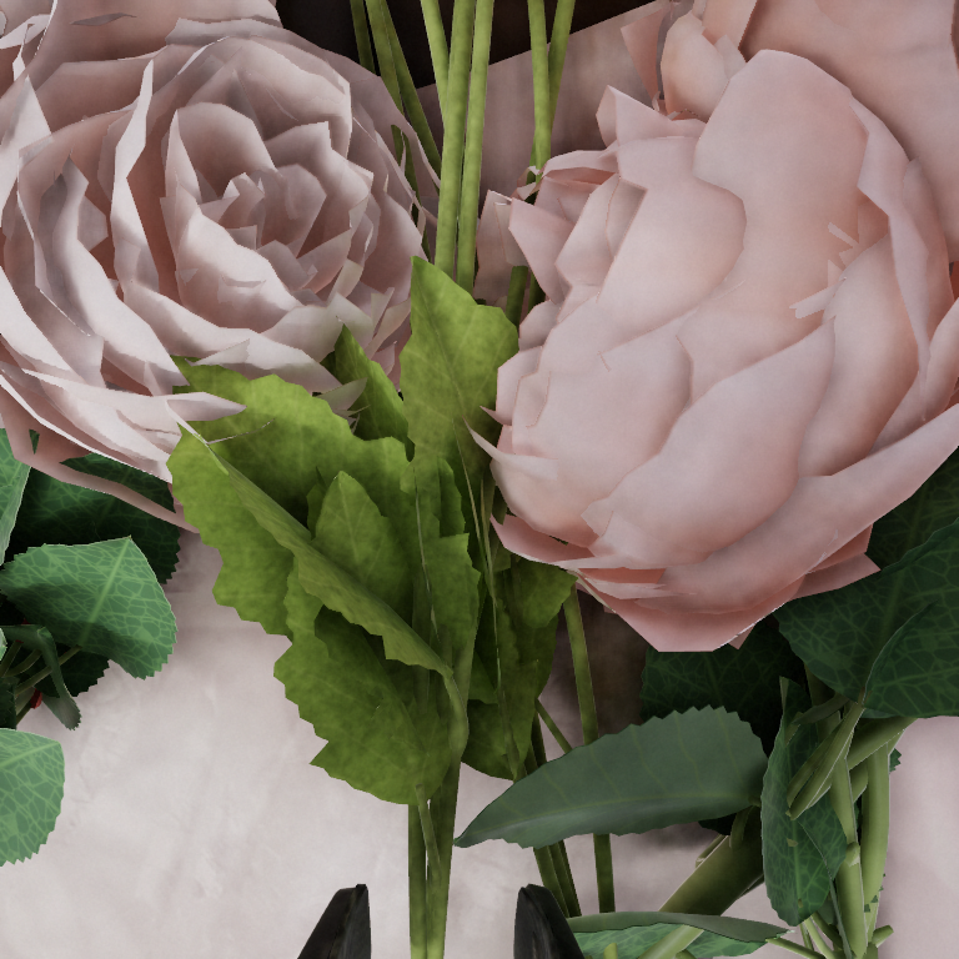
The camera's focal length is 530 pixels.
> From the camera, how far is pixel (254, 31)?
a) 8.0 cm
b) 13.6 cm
a
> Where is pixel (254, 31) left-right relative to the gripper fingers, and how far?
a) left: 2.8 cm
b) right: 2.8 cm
a
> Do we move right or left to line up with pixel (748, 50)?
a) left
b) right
b
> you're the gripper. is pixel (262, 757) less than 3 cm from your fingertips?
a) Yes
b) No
b
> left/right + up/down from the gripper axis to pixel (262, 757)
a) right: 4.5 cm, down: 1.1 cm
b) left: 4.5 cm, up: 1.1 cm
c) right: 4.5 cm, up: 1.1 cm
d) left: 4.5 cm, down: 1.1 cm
d
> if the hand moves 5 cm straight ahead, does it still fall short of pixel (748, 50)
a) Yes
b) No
b
